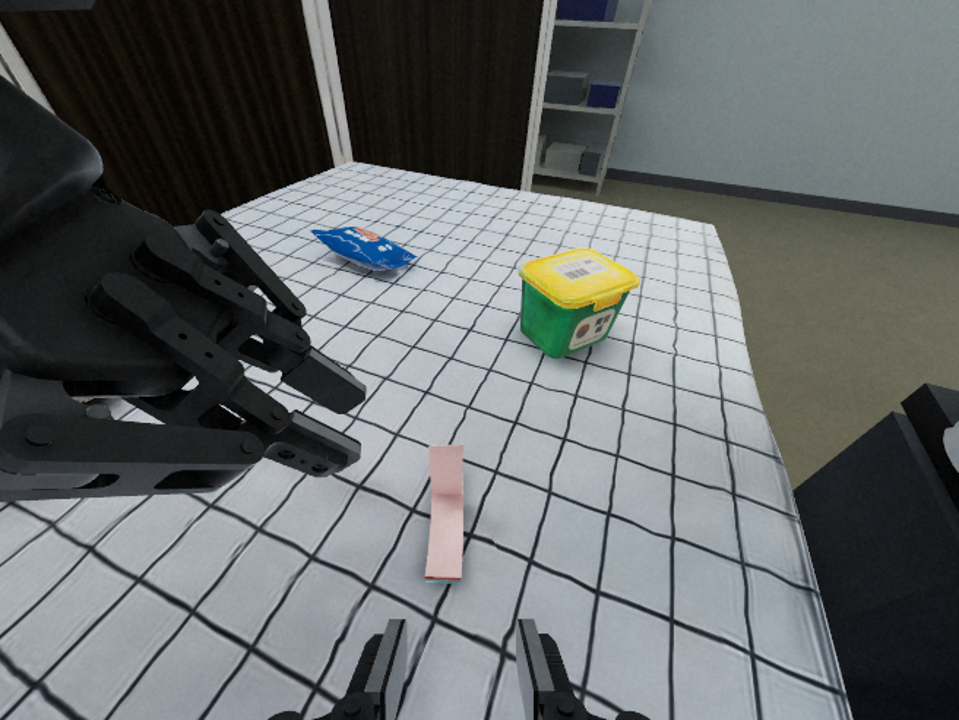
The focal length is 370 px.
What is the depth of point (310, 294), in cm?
40.7
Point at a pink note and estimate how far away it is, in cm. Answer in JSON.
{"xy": [443, 473], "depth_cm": 22.2}
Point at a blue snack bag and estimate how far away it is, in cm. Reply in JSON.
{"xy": [342, 242], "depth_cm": 43.3}
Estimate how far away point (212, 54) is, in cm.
71.6
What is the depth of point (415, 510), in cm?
23.4
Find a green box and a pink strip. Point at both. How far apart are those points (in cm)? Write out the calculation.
Green box: at (540, 313), depth ≈ 32.5 cm
Pink strip: at (440, 537), depth ≈ 21.5 cm
Difference in the image plane ≈ 16.8 cm
Depth difference = 32.5 − 21.5 = 11.0 cm
Straight-line distance = √(difference in the image plane² + depth difference²) = √(16.8² + 11.0²) = 20.1 cm
